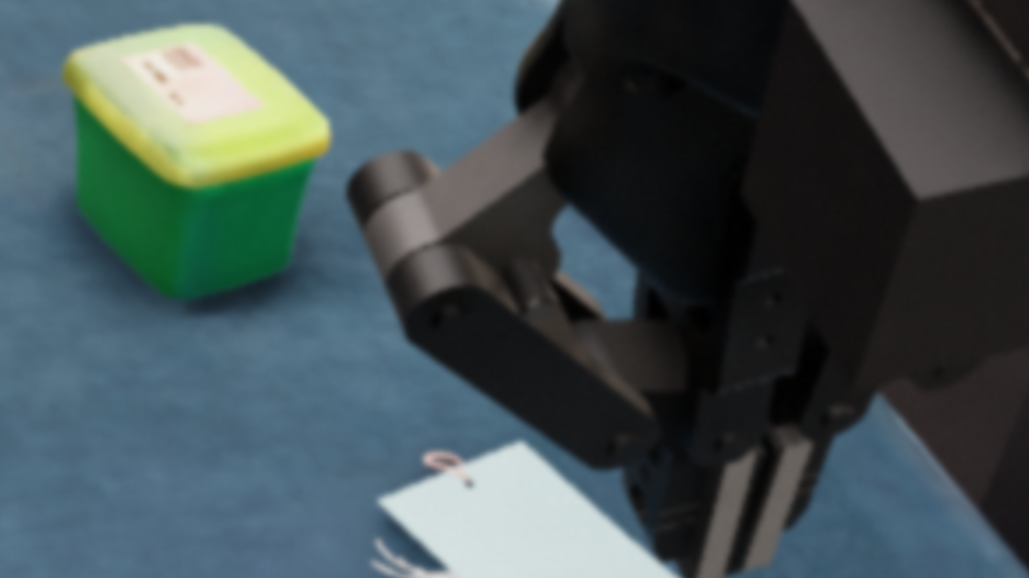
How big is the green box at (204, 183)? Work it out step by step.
True size ≈ 10.6 cm
Edges: (187, 24), (216, 292)
Size in pixels = √((216 − 187)² + (292 − 24)²) = 270 px
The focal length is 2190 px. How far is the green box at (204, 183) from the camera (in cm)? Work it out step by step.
Depth = focal length × true size / size in pixels = 2190 × 10.6 / 270 = 86.0 cm
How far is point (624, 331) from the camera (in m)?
0.323
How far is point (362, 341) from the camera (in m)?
0.830
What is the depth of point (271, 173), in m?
0.805
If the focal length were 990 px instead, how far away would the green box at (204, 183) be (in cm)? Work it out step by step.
Depth = focal length × true size / size in pixels = 990 × 10.6 / 270 = 38.9 cm
